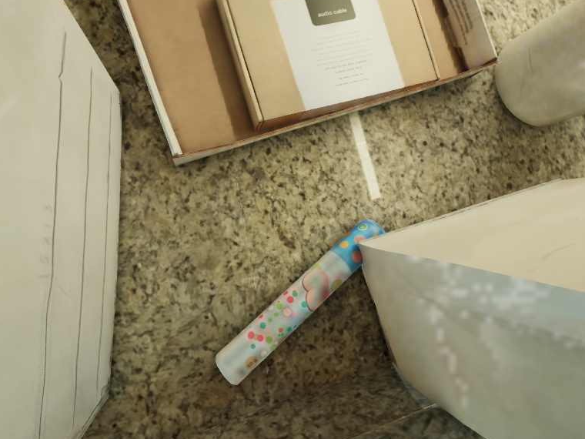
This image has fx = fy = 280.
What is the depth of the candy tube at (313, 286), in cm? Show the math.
Real size ≈ 21.9 cm
Edges: (222, 373), (379, 224)
Size in pixels = √((379 − 222)² + (373 − 224)²) = 216 px
Depth = focal length × real size / size in pixels = 280 × 21.9 / 216 = 28.4 cm
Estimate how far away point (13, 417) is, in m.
0.14
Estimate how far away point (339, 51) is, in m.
0.31
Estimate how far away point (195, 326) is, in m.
0.29
